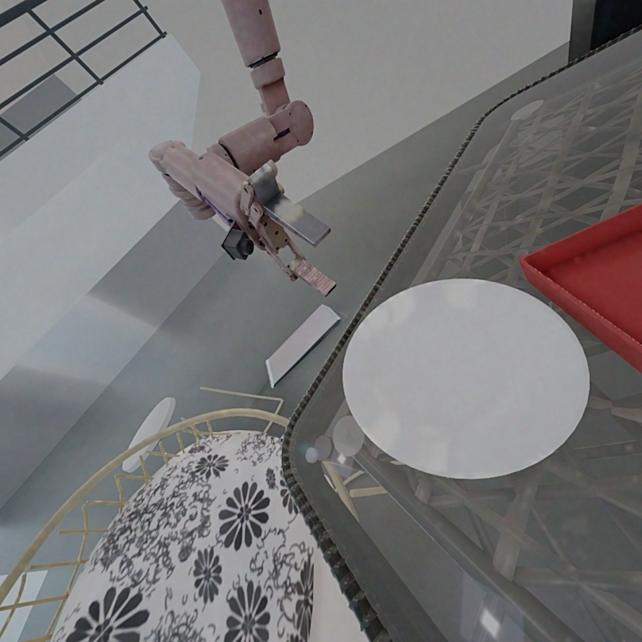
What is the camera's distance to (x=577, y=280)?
0.443 feet

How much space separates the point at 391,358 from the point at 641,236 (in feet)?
0.577

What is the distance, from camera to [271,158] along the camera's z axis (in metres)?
0.380

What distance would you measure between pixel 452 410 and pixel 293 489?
149mm

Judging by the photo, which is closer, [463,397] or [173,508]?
[463,397]

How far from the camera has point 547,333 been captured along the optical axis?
0.397ft

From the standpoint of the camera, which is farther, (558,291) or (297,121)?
(297,121)

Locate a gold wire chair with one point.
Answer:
[177, 427]

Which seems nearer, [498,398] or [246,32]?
[498,398]

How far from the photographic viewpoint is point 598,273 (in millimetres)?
130

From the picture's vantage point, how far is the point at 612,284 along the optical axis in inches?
4.86

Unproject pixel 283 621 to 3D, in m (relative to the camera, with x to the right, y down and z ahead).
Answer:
(-0.053, 0.428, 0.283)

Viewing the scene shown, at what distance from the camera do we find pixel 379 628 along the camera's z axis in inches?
4.14

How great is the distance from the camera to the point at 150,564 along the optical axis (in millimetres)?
328

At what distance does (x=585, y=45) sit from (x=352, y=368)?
62.8cm

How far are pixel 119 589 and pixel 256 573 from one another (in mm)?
207

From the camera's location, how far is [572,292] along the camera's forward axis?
133 mm

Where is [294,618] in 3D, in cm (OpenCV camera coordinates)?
(-3.7, 41.9, 28.0)

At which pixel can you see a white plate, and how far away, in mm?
(501,366), 133 mm
